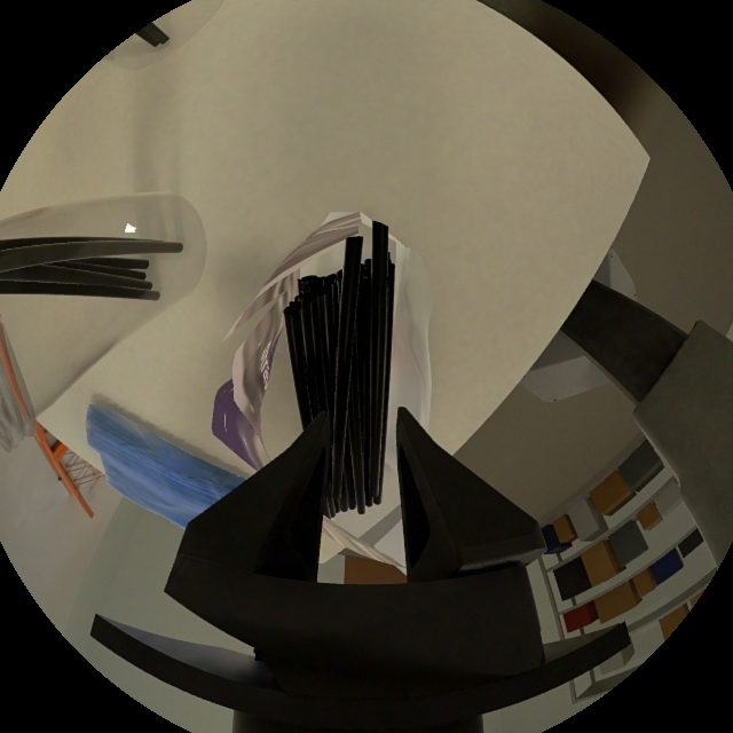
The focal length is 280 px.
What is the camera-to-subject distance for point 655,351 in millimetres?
231

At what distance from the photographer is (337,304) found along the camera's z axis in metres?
0.157

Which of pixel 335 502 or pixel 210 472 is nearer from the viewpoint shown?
pixel 335 502

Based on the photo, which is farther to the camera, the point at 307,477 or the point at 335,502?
the point at 335,502

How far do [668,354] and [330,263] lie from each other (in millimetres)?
422

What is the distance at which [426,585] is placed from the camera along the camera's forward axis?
3.7 centimetres

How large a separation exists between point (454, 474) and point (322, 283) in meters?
0.150

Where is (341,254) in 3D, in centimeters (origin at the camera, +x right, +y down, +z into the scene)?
(-1.7, -7.8, 18.5)

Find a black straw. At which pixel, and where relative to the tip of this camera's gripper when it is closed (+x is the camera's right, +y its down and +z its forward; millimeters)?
(343, 391), offset (-13, -7, 57)

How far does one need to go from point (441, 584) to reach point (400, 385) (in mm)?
204

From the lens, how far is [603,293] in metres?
0.347

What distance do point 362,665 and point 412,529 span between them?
64mm

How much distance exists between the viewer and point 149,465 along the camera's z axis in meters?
0.277

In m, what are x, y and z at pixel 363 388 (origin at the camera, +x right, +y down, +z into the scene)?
(-0.002, 0.016, 0.196)

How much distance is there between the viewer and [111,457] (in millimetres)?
272

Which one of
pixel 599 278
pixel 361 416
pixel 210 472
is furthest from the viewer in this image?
pixel 599 278

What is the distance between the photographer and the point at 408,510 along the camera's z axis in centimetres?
9.1

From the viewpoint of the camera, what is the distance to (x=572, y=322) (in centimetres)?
40.1
